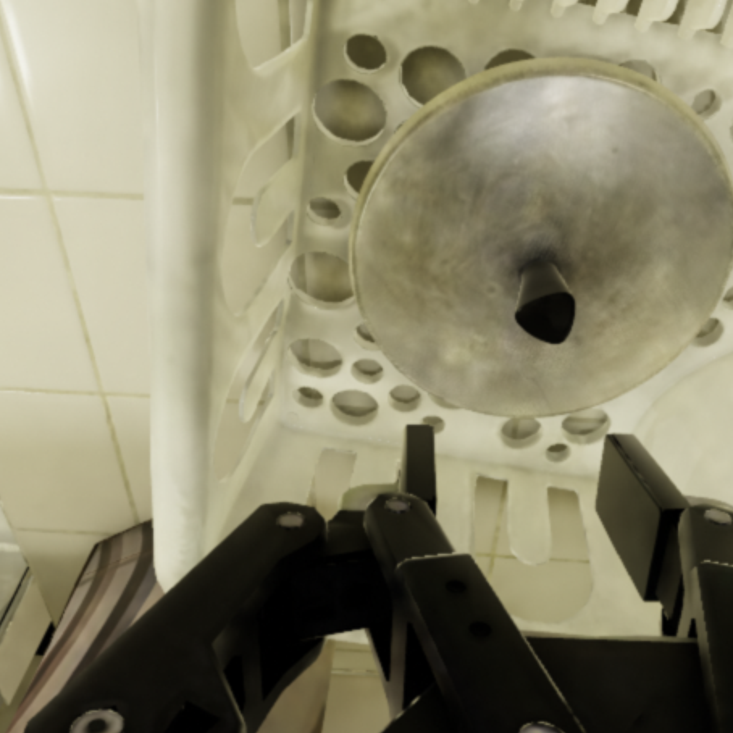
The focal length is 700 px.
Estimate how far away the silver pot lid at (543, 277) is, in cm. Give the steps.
True span ≈ 15.2 cm
Opposite edges: (543, 58), (543, 417)
Span in pixels = 417 - 58 = 359 px
Depth = focal length * true span / span in pixels = 700 * 15.2 / 359 = 29.6 cm
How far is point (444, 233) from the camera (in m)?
0.270
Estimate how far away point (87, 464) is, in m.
0.404
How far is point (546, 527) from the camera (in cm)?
34.4
